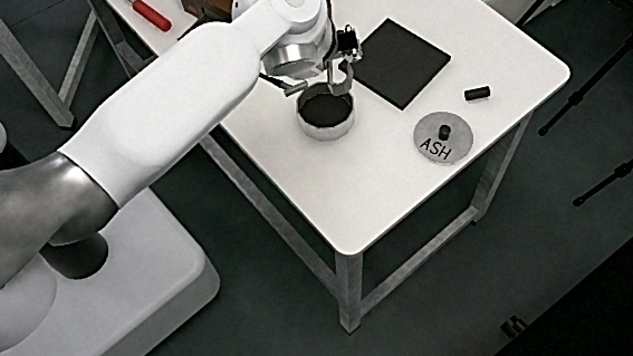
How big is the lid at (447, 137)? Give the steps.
Actual size ≈ 11.0 cm
Edges: (413, 137), (473, 137)
Size in the image = 473 − 413 = 60 px
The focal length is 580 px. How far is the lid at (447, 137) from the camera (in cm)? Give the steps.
Depth = focal length × actual size / size in the image = 580 × 11.0 / 60 = 106.3 cm
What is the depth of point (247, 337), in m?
1.62
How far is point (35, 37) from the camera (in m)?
2.13
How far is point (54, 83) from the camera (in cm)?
203.1
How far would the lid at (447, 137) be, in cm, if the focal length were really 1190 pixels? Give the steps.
Depth = focal length × actual size / size in the image = 1190 × 11.0 / 60 = 218.2 cm
